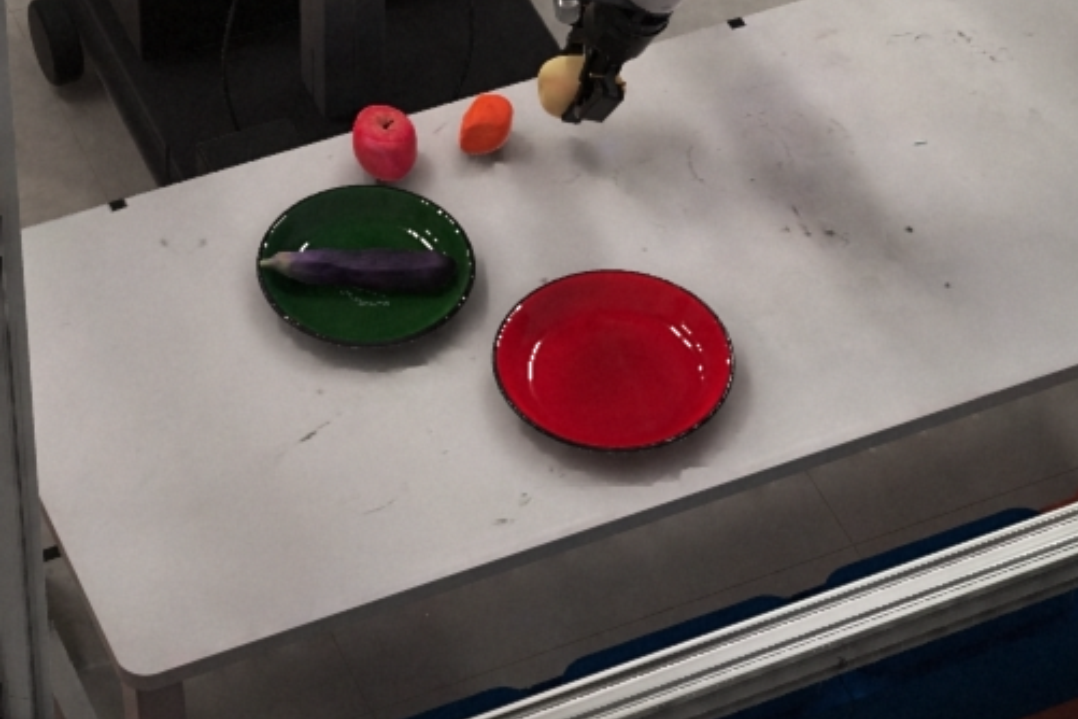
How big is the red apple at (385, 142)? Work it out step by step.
Actual size ≈ 8.0 cm
Edges: (385, 105), (385, 180)
Apparent size = 180 − 105 = 75 px
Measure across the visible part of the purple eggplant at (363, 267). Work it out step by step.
Actual size ≈ 20.4 cm
Edges: (258, 263), (455, 272)
Apparent size = √((455 − 258)² + (272 − 263)²) = 197 px
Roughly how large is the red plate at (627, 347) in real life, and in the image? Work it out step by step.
Actual size ≈ 24.6 cm
Edges: (493, 361), (735, 361)
Apparent size = 735 − 493 = 242 px
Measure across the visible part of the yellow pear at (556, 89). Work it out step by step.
Actual size ≈ 6.4 cm
Edges: (551, 115), (563, 56)
Apparent size = √((563 − 551)² + (115 − 56)²) = 60 px
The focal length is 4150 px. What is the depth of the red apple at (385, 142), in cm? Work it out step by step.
Depth = focal length × actual size ÷ apparent size = 4150 × 8.0 ÷ 75 = 442.7 cm
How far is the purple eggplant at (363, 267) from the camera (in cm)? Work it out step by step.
Depth = focal length × actual size ÷ apparent size = 4150 × 20.4 ÷ 197 = 429.7 cm
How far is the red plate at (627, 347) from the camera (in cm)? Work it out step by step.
Depth = focal length × actual size ÷ apparent size = 4150 × 24.6 ÷ 242 = 421.9 cm
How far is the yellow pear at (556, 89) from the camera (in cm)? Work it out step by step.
Depth = focal length × actual size ÷ apparent size = 4150 × 6.4 ÷ 60 = 442.7 cm
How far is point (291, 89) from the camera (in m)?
5.084
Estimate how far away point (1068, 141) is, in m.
4.518
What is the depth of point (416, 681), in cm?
463.2
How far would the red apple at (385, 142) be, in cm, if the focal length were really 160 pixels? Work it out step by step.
Depth = focal length × actual size ÷ apparent size = 160 × 8.0 ÷ 75 = 17.1 cm
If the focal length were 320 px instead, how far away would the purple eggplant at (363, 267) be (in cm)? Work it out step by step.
Depth = focal length × actual size ÷ apparent size = 320 × 20.4 ÷ 197 = 33.1 cm
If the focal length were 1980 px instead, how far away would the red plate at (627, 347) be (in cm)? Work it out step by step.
Depth = focal length × actual size ÷ apparent size = 1980 × 24.6 ÷ 242 = 201.3 cm
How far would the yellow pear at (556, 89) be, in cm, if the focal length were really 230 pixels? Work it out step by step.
Depth = focal length × actual size ÷ apparent size = 230 × 6.4 ÷ 60 = 24.5 cm
